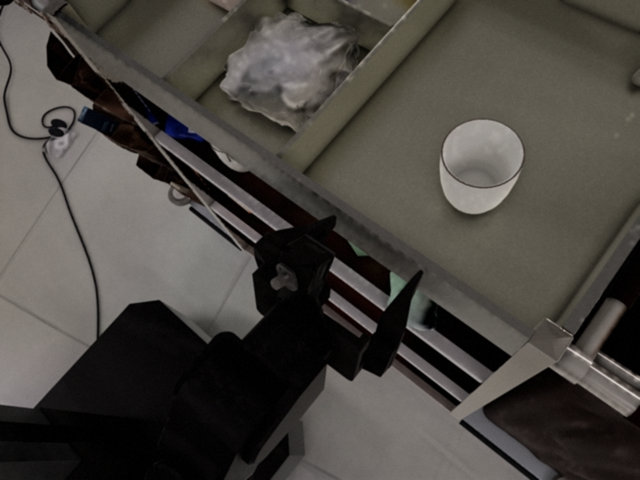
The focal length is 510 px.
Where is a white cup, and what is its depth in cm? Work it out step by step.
Pixel: (496, 165)
Endpoints: (459, 209), (497, 121)
Apparent size = sqrt((497 - 459)**2 + (209 - 121)**2) = 96 px
True size ~ 9.7 cm
Distance from the camera = focal length * true size / apparent size = 510 * 9.7 / 96 = 51.5 cm
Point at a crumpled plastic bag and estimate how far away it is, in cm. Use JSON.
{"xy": [291, 86], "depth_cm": 61.7}
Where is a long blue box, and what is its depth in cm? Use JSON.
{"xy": [98, 122], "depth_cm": 113.4}
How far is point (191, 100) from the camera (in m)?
0.60
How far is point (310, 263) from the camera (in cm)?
31.0
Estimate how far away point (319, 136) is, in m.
0.60
